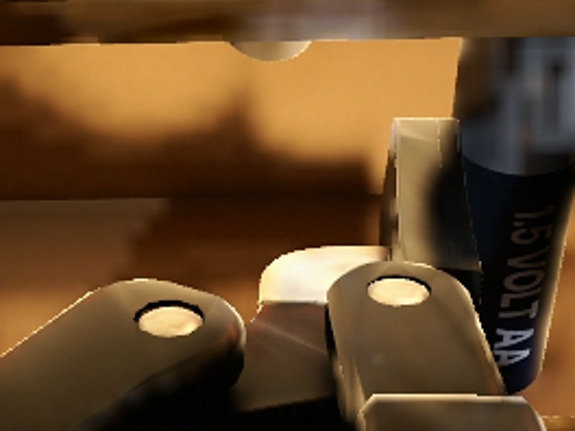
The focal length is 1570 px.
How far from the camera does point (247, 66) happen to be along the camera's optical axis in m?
0.252

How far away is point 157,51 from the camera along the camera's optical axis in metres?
0.248

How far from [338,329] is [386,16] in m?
0.024

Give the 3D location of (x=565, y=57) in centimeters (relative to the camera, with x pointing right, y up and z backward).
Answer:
(2.7, 1.5, -15.3)

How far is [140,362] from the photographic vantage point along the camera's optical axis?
0.371ft

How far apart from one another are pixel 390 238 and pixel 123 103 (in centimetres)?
11.0

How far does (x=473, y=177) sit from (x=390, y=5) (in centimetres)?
4.7

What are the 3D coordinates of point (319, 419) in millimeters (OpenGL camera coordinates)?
(2, -16, -120)

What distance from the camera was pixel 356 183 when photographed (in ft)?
0.946

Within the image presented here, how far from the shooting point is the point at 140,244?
286mm

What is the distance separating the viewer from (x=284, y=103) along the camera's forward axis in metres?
0.263

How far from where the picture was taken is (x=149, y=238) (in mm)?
287

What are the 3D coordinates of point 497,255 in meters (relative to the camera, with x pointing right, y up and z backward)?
(0.022, -0.004, -0.168)

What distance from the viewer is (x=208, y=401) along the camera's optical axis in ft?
0.380

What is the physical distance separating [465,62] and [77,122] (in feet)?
0.394

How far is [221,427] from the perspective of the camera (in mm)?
117

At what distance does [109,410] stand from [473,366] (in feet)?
0.087
